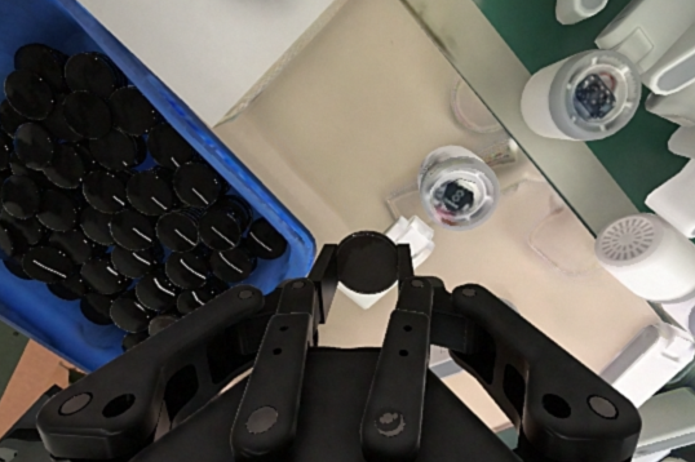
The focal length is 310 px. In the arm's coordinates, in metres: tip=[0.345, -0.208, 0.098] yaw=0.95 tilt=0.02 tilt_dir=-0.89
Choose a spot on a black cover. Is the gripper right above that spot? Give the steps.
Black cover: pixel (88, 76)
Spot straight below the gripper: (378, 196)
Gap right in the image ≈ -0.216 m
Gap up in the image ≈ 0.103 m
Image right, in the arm's axes = (cos(yaw), sin(yaw)) = (cos(0.95), sin(0.95)) = (0.582, 0.813)
Image up, in the arm's axes = (-sin(yaw), cos(yaw)) = (-0.813, 0.582)
Move = gap right · image right + gap up · image up = -0.216 · (0.582, 0.813) + 0.103 · (-0.813, 0.582) = (-0.209, -0.116) m
Target = tip + move = (0.345, -0.208) + (-0.209, -0.116) = (0.136, -0.324) m
Length of the move = √((-0.209)² + (-0.116)²) = 0.239 m
Lined up (within 0.02 m)? 0.239 ≥ 0.02, so no
